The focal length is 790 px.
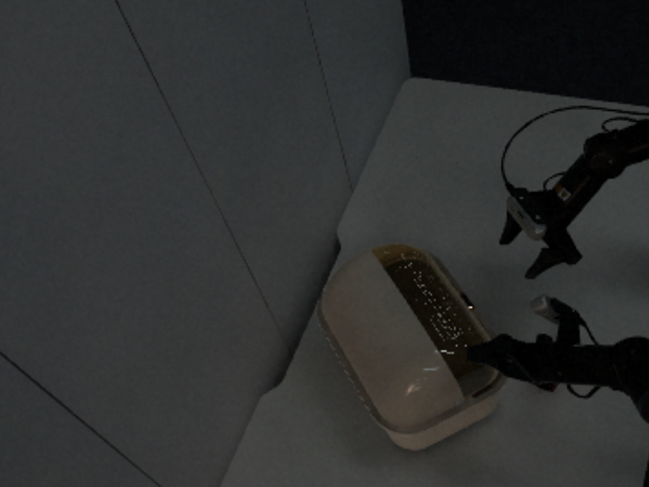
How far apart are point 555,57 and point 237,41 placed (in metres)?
2.043

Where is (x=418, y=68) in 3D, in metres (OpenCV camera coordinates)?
(0.354, -0.669, 3.070)

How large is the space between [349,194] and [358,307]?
48.8 cm

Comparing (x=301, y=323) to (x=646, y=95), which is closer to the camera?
(x=301, y=323)

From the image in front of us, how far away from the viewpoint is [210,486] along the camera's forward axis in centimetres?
146.2

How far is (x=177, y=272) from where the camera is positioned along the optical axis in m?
1.189

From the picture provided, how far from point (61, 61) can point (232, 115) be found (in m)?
0.414

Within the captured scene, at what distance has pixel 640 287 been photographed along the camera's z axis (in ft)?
5.201

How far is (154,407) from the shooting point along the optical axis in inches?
47.53

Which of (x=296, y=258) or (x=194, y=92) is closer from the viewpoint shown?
(x=194, y=92)

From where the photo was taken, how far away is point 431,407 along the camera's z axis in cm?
133.4

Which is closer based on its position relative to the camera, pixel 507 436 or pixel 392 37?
pixel 507 436

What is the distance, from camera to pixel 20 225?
2.790 feet

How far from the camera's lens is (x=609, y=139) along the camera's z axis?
4.103 feet

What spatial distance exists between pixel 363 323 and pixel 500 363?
280 mm

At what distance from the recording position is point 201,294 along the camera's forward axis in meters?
1.274

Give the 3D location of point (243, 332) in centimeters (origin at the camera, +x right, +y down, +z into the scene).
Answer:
(-15.2, 16.7, 145.6)
